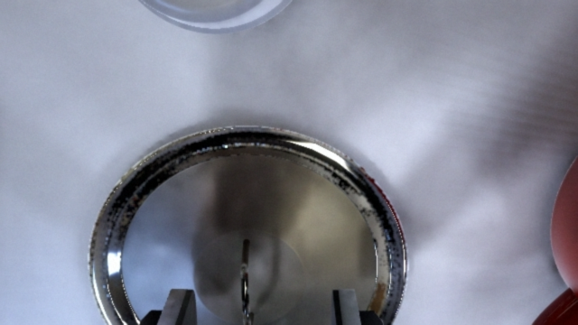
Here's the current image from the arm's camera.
For this image, determine the depth of the point at x=100, y=211. In centimeters, please.
The camera is 17.7 cm from the point at x=100, y=211.

For this image, determine the depth of the point at x=83, y=75. In centimeters, please.
The camera is 16.5 cm from the point at x=83, y=75.

For this image, determine the depth of the point at x=103, y=259. In centimeters, please.
The camera is 18.3 cm from the point at x=103, y=259.

For this image, determine the depth of the point at x=233, y=324. In centimeters, please.
The camera is 19.2 cm from the point at x=233, y=324.

For this image, determine the depth of the point at x=228, y=68. In centimeters, please.
The camera is 16.5 cm from the point at x=228, y=68.

